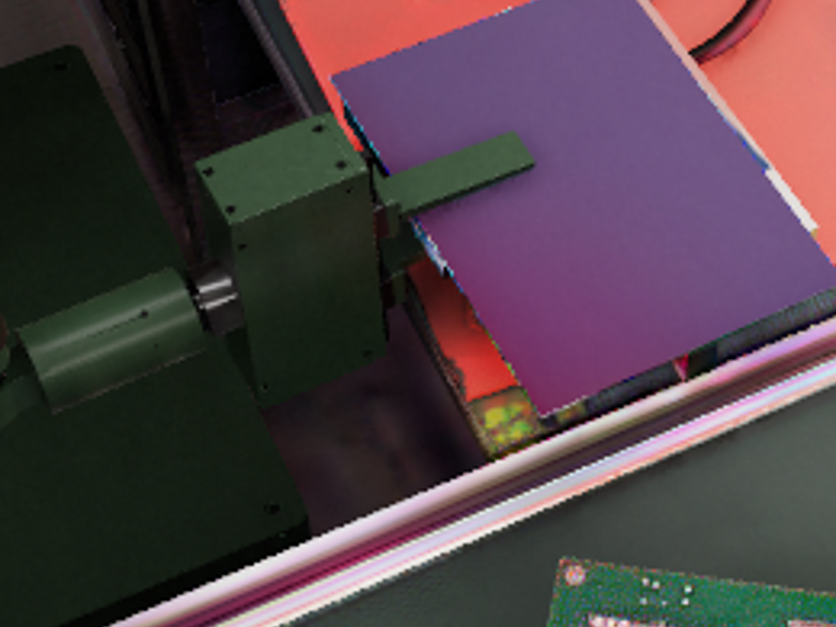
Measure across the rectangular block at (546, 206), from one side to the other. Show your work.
Real size ≈ 17.8 cm
Opposite edges: (440, 276), (719, 94)
Apparent size = sqrt((719 - 440)^2 + (276 - 94)^2) = 333 px
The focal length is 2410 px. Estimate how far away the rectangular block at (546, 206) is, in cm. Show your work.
Distance = focal length * real size / apparent size = 2410 * 17.8 / 333 = 128.8 cm
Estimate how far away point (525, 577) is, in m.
1.14
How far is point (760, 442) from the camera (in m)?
1.20
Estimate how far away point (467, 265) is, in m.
1.18
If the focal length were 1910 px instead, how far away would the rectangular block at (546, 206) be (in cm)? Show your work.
Distance = focal length * real size / apparent size = 1910 * 17.8 / 333 = 102.1 cm
